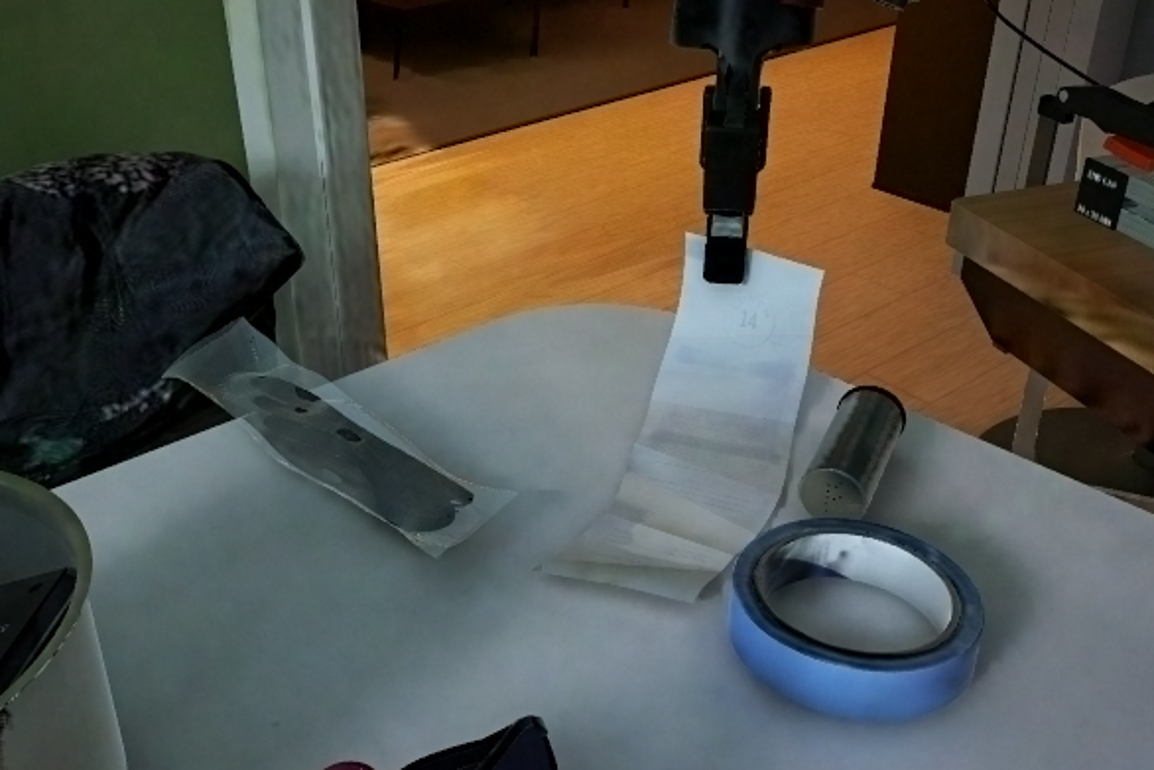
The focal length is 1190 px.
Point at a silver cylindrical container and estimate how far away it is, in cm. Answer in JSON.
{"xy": [859, 422], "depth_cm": 57.3}
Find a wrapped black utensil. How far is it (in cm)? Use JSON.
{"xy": [262, 390], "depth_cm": 65.8}
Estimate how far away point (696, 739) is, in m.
0.44
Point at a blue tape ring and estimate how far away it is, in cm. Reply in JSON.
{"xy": [879, 554], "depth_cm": 50.8}
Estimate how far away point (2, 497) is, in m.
0.42
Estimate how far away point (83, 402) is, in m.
1.01
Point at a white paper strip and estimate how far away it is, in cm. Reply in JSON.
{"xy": [733, 363], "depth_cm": 66.1}
